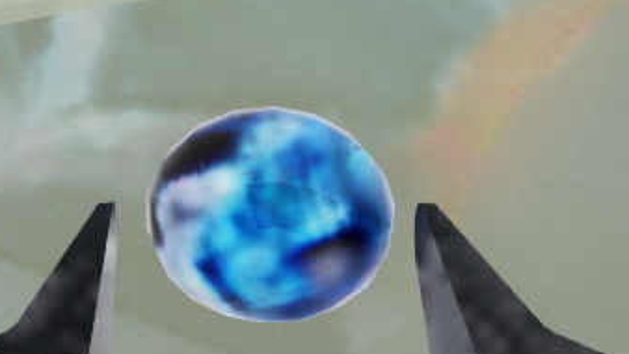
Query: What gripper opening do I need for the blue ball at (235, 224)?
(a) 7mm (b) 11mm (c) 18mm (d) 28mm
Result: d
